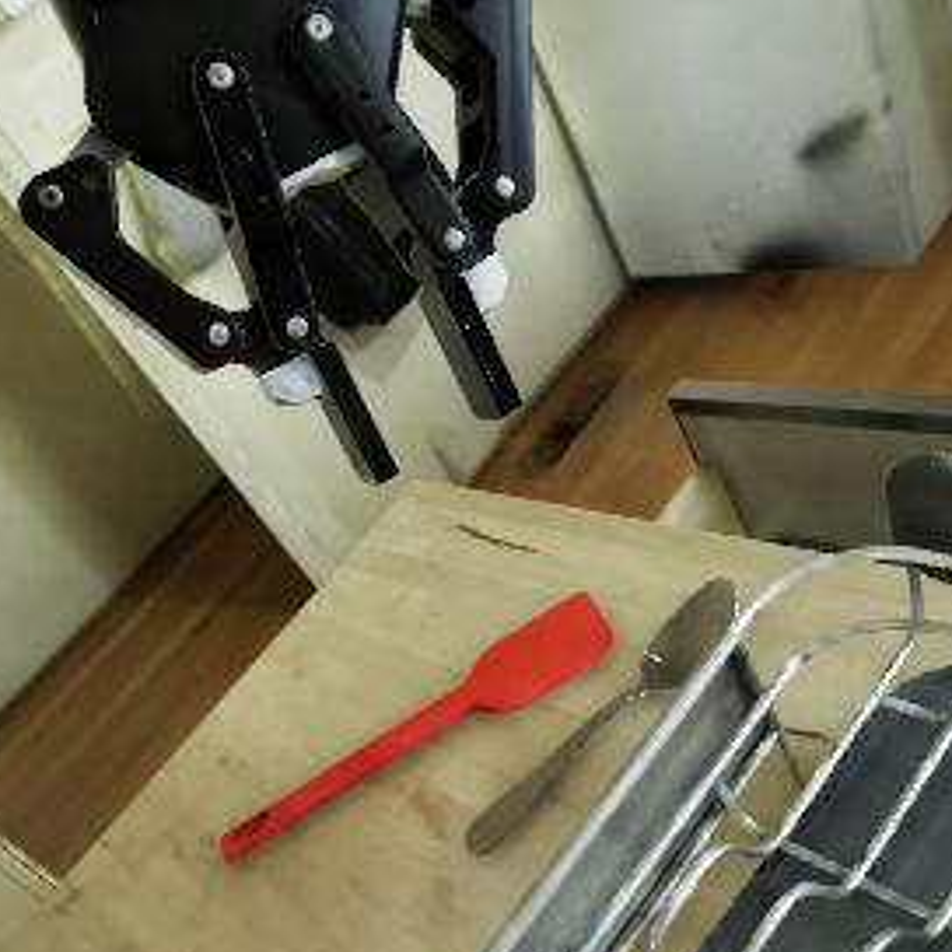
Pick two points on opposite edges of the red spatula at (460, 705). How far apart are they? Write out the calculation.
Physical size ≈ 25.8 cm
Opposite edges: (224, 853), (604, 616)
Apparent size = √((604 − 224)² + (853 − 616)²) = 448 px
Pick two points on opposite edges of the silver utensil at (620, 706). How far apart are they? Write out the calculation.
Physical size ≈ 18.7 cm
Opposite edges: (476, 856), (734, 589)
Apparent size = √((734 − 476)² + (856 − 589)²) = 371 px
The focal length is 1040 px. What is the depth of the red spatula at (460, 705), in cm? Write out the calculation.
Distance = focal length × physical size ÷ apparent size = 1040 × 25.8 ÷ 448 = 59.9 cm
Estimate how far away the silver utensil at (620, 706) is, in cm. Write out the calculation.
Distance = focal length × physical size ÷ apparent size = 1040 × 18.7 ÷ 371 = 52.4 cm
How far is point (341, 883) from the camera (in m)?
0.555
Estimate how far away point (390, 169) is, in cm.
24.5
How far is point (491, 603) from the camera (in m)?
0.650
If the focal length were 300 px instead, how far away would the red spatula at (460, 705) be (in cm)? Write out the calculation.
Distance = focal length × physical size ÷ apparent size = 300 × 25.8 ÷ 448 = 17.3 cm
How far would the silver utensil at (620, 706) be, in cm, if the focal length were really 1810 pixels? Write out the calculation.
Distance = focal length × physical size ÷ apparent size = 1810 × 18.7 ÷ 371 = 91.2 cm
